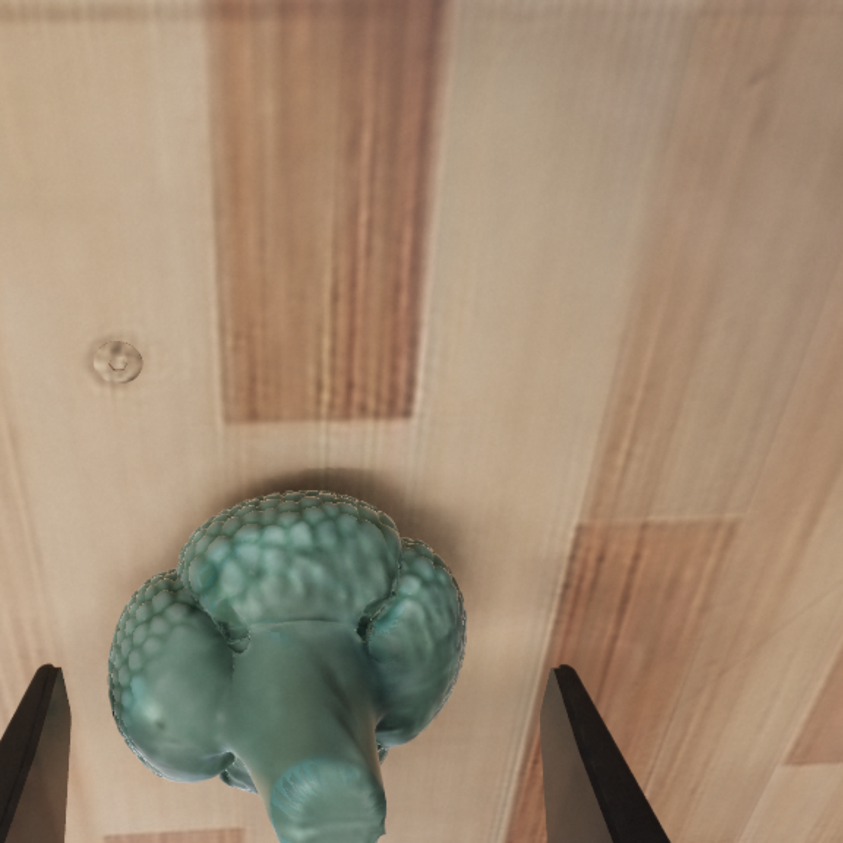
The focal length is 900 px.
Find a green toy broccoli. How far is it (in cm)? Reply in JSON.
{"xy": [308, 634], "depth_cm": 12.2}
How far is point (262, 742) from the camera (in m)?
0.113
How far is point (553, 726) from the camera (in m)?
0.123
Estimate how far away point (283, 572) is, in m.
0.124
